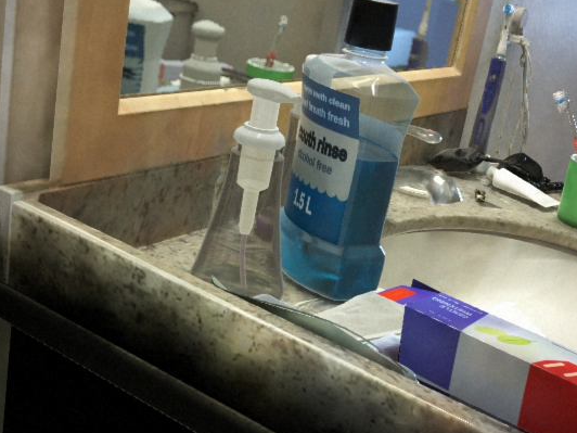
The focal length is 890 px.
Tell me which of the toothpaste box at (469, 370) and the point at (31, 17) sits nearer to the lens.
the toothpaste box at (469, 370)
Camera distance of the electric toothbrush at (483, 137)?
1336mm
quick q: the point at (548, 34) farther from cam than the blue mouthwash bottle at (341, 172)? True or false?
true
